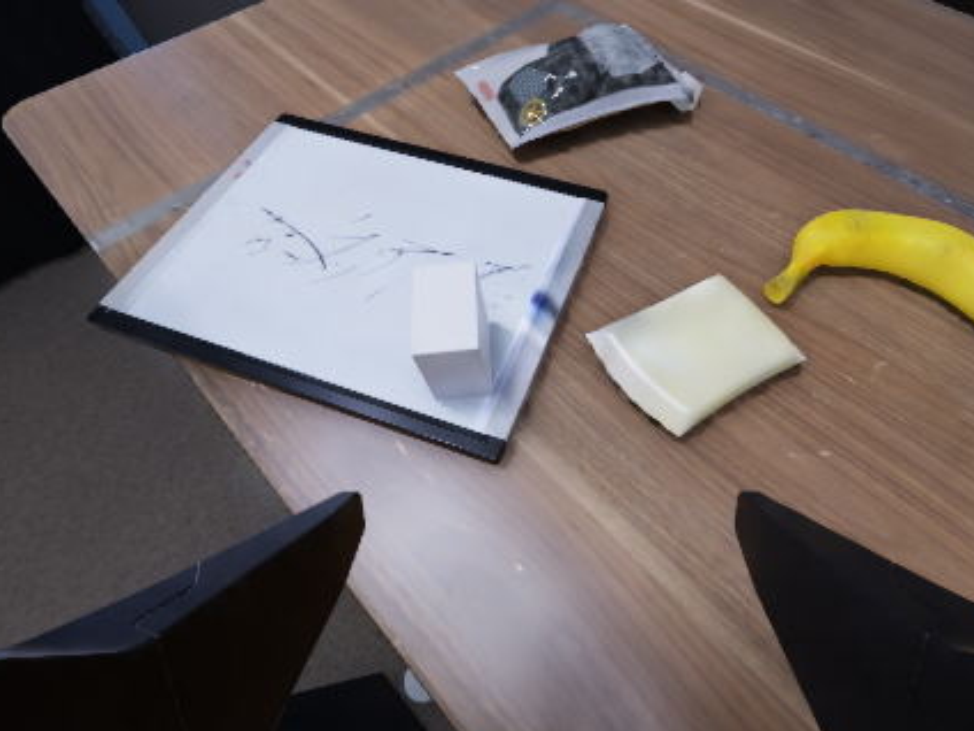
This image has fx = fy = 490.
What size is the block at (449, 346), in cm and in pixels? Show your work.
Actual span ≈ 7.2 cm
Endpoints: (445, 264), (453, 399)
Span in the image = sqrt((453 - 445)^2 + (399 - 264)^2) = 135 px
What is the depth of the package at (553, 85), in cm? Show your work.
Actual span ≈ 15.3 cm
Endpoints: (480, 101), (668, 62)
Span in the image = sqrt((668 - 480)^2 + (101 - 62)^2) = 192 px
Distance from the camera = focal length * actual span / span in the image = 490 * 15.3 / 192 = 39.0 cm
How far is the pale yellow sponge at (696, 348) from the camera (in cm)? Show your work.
Actual span ≈ 7.2 cm
Endpoints: (666, 299), (728, 402)
Span in the image = sqrt((728 - 666)^2 + (402 - 299)^2) = 120 px
Distance from the camera = focal length * actual span / span in the image = 490 * 7.2 / 120 = 29.4 cm
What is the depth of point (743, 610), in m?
0.235
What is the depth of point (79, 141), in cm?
39.5
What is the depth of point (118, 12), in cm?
123.9
